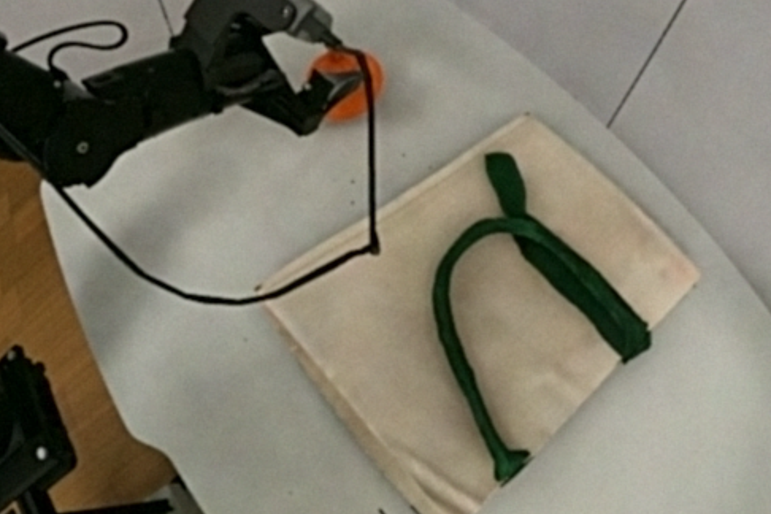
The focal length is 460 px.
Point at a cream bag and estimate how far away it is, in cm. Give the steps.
Position in the image: (416, 333)
Edges: (391, 201), (575, 410)
Size in pixels = √((575 - 391)² + (410 - 201)²) = 278 px
Physical size ≈ 24.0 cm
Distance = focal length × physical size / size in pixels = 460 × 24.0 / 278 = 39.7 cm
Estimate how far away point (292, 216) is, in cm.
42.5
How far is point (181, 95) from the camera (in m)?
0.243
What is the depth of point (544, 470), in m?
0.364
